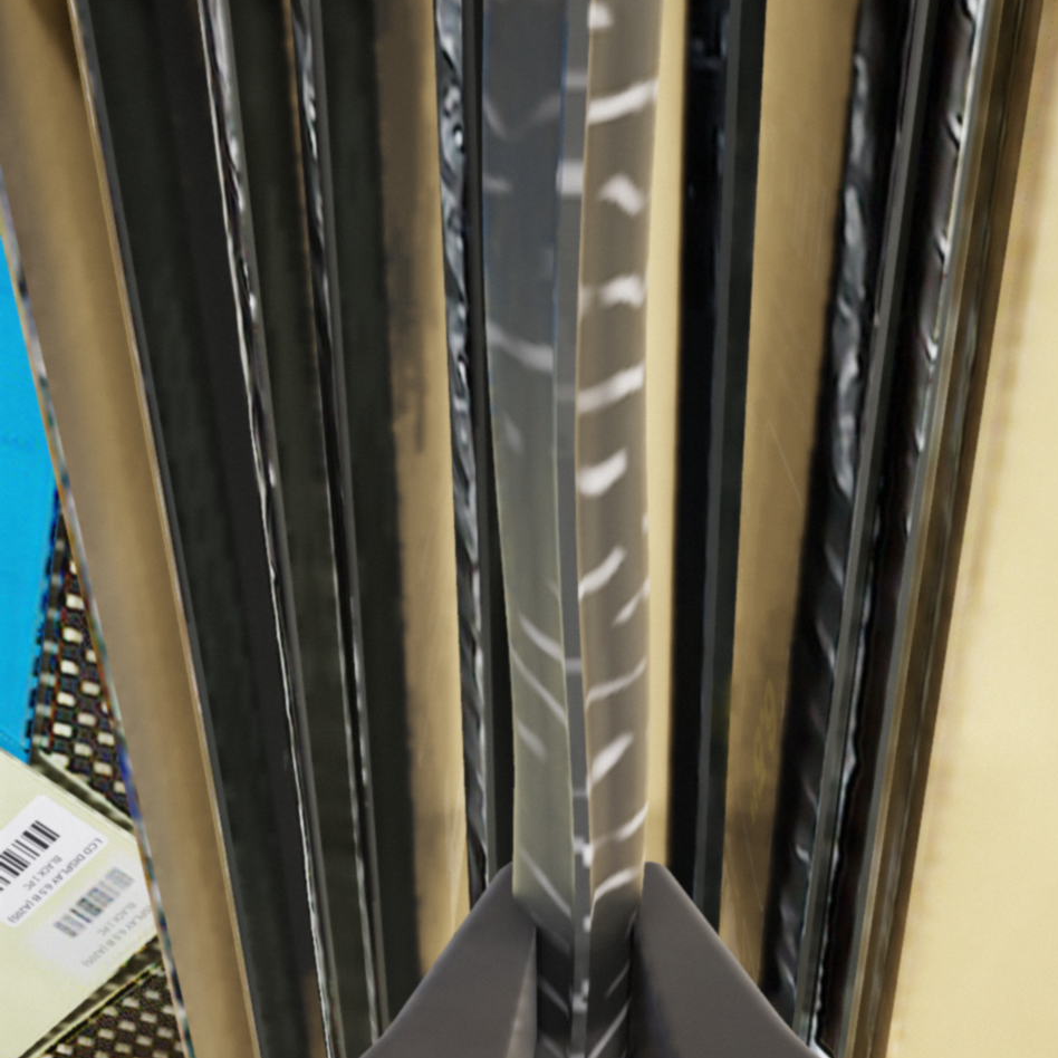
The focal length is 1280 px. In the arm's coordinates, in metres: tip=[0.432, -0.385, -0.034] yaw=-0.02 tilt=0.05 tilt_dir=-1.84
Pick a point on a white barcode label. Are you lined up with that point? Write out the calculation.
White barcode label: at (39, 838)
Where the gripper would land: (583, 848)
Error right in the picture ≈ -0.117 m
Error up in the picture ≈ -0.103 m
Picture right, in the arm's axes = (cos(yaw), sin(yaw)) = (cos(-0.02), sin(-0.02)) = (1.000, -0.020)
Picture up, in the arm's axes = (-sin(yaw), cos(yaw)) = (0.020, 1.000)
Move = error right × picture right + error up × picture up = -0.117 × (1.000, -0.020) + (-0.103) × (0.020, 1.000) = (-0.119, -0.101) m
Goal = tip + move = (0.432, -0.385) + (-0.119, -0.101) = (0.313, -0.486) m
Length of the move = √((-0.119)² + (-0.101)²) = 0.156 m
Lined up (within 0.02 m)? 0.156 ≥ 0.02, so no
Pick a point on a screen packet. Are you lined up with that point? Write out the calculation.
Screen packet: at (974, 50)
Where the gripper would land: (583, 848)
Error right in the picture ≈ 0.033 m
Error up in the picture ≈ 0.066 m
Picture right, in the arm's axes = (cos(yaw), sin(yaw)) = (cos(-0.02), sin(-0.02)) = (1.000, -0.020)
Picture up, in the arm's axes = (-sin(yaw), cos(yaw)) = (0.020, 1.000)
Move = error right × picture right + error up × picture up = 0.033 × (1.000, -0.020) + 0.066 × (0.020, 1.000) = (0.034, 0.065) m
Goal = tip + move = (0.432, -0.385) + (0.034, 0.065) = (0.466, -0.320) m
Length of the move = √(0.034² + 0.065²) = 0.073 m
Lined up (within 0.02 m)? 0.073 ≥ 0.02, so no
